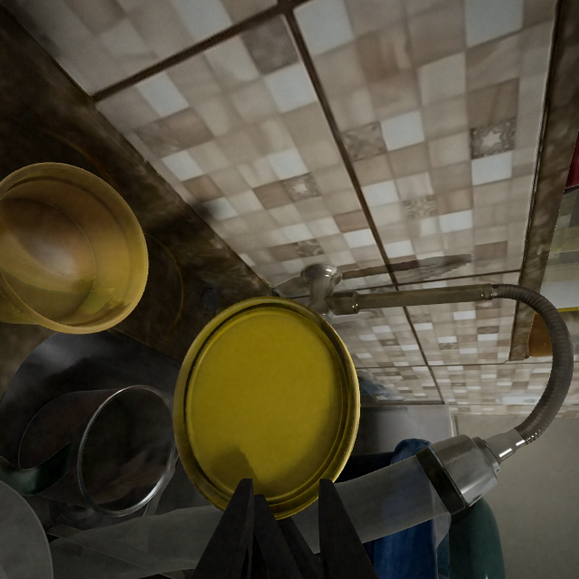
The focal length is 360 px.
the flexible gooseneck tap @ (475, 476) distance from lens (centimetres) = 26.3
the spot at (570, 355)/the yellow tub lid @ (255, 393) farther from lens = spot at (570, 355)
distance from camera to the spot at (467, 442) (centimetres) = 27.6
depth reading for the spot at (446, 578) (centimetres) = 62.4
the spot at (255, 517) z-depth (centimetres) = 17.5
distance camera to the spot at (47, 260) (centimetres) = 27.5
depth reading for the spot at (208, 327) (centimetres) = 23.1
